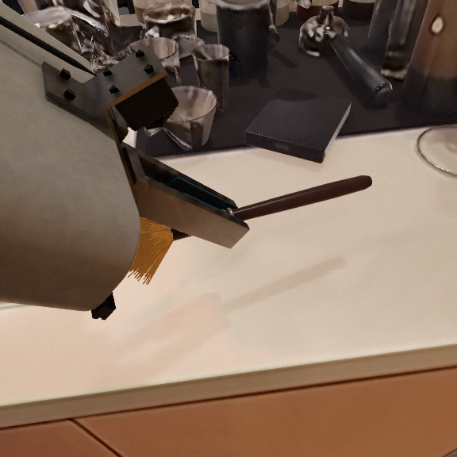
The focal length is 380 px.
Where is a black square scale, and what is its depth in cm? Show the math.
Pixel: (301, 130)
Endpoints: (260, 112), (338, 133)
Apparent span = √((338 - 260)² + (133 - 112)²) = 81 px
Physical span ≈ 8.8 cm
Distance = focal length · physical span / apparent span = 380 · 8.8 / 81 = 41.3 cm
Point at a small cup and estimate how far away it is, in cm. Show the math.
Pixel: (217, 79)
Endpoints: (197, 78), (228, 78)
Apparent span = 228 - 197 = 31 px
Physical span ≈ 3.4 cm
Distance = focal length · physical span / apparent span = 380 · 3.4 / 31 = 41.7 cm
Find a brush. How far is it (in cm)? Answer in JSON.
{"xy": [242, 213], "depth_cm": 24.4}
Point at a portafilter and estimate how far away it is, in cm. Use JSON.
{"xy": [322, 41], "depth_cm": 52.8}
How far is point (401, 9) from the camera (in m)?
0.436
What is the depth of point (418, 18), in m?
0.429
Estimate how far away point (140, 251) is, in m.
0.213
